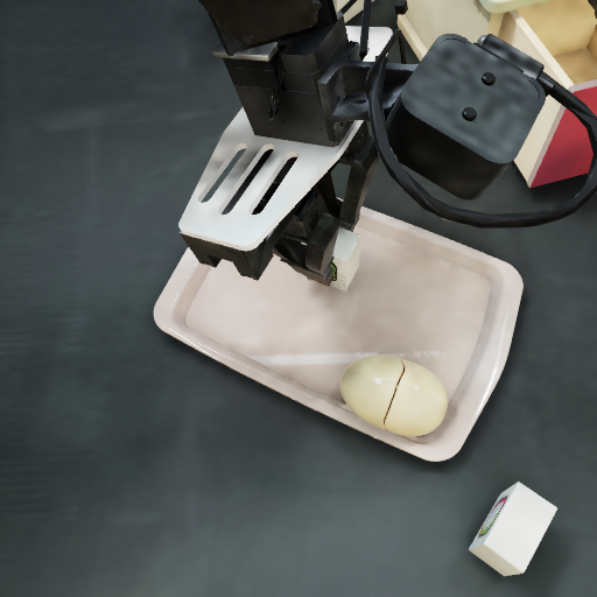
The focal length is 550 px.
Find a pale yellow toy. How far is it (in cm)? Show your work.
Location: (412, 418)
Edge pixels: (410, 435), (428, 369)
Apparent span = √((428 − 410)² + (435 − 369)²) = 68 px
Real span ≈ 3.8 cm
Distance from the camera = focal length × real span ÷ apparent span = 550 × 3.8 ÷ 68 = 30.7 cm
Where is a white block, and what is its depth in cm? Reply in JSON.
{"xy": [527, 517], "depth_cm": 27.2}
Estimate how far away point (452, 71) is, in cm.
20.2
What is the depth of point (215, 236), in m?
0.233
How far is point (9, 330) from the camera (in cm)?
38.8
